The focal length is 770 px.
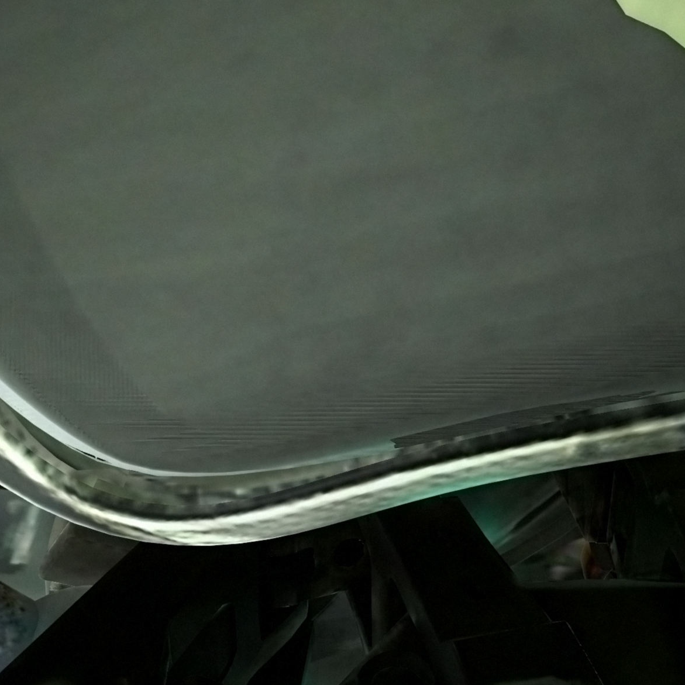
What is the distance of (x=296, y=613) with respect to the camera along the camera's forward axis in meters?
0.122

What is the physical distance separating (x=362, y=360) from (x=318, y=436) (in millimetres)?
15

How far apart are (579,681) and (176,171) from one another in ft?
0.181

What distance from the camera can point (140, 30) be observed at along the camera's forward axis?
0.171 feet

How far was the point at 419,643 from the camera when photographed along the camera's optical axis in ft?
0.283

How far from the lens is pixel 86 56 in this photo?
0.172 feet

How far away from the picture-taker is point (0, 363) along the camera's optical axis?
6.7 cm

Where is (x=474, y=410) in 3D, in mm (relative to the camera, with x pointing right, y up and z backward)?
(12, -6, -69)

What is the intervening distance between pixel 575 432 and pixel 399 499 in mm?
20

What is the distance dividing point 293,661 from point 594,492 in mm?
122

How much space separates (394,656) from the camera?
0.086 m

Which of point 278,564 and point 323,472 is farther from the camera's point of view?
point 278,564

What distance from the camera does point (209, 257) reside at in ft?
0.171

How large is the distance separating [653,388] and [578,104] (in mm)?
33

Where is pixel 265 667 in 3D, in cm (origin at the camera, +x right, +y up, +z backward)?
(-2.2, -9.4, -22.0)

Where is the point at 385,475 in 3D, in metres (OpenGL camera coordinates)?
(0.004, -0.013, -0.077)

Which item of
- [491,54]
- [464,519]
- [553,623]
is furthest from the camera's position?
[464,519]

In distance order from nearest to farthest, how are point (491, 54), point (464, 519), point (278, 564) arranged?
point (491, 54) → point (464, 519) → point (278, 564)

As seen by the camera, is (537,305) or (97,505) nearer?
(537,305)

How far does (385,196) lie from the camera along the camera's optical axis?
1.95 inches

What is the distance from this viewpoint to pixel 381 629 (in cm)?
10.0

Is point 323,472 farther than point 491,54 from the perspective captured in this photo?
Yes
